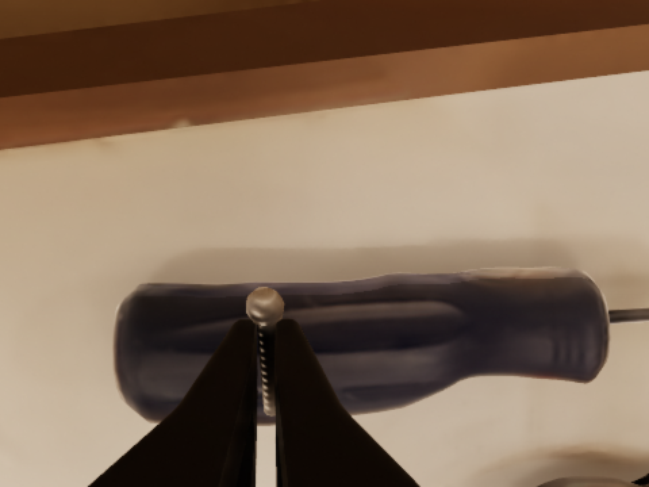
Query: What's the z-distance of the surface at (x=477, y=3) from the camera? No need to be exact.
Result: 21cm
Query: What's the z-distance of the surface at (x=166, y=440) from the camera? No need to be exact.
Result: 11cm
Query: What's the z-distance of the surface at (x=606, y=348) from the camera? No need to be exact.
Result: 21cm
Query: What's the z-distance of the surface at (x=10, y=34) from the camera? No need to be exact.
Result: 104cm
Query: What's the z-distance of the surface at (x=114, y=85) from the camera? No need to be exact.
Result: 20cm
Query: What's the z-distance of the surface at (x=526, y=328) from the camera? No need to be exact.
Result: 20cm
